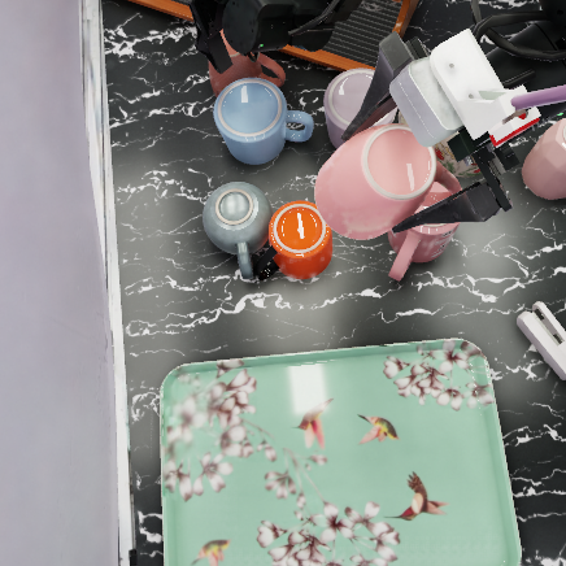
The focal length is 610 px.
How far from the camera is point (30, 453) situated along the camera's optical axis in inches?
23.63

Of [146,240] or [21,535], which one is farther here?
[146,240]

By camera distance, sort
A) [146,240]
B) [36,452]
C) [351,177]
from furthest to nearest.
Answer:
[146,240], [36,452], [351,177]

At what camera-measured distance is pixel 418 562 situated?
761 mm

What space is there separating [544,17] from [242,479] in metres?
0.64

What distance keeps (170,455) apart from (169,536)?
0.10 metres

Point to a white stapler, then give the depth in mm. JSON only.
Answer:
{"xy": [553, 336], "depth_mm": 809}

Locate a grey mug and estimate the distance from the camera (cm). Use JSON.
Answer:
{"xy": [244, 204], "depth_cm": 82.1}

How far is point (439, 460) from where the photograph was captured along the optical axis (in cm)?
79.2

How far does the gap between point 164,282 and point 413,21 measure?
57.1 cm

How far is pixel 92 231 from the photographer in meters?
0.90

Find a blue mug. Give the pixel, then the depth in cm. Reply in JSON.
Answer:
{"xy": [246, 127], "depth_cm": 85.5}

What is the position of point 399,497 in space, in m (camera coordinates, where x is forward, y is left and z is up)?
(0.783, -0.148, -0.273)

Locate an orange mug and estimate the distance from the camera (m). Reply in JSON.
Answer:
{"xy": [312, 242], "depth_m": 0.802}

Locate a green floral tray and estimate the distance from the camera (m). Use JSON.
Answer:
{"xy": [374, 475], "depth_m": 0.792}

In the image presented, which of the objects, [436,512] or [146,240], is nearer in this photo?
[436,512]

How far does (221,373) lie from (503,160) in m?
0.56

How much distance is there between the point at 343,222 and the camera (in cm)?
50.5

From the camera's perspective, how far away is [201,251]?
0.90 metres

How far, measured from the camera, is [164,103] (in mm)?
971

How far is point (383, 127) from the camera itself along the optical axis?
0.44 metres

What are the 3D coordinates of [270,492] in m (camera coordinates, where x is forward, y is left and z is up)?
(0.795, 0.016, -0.271)
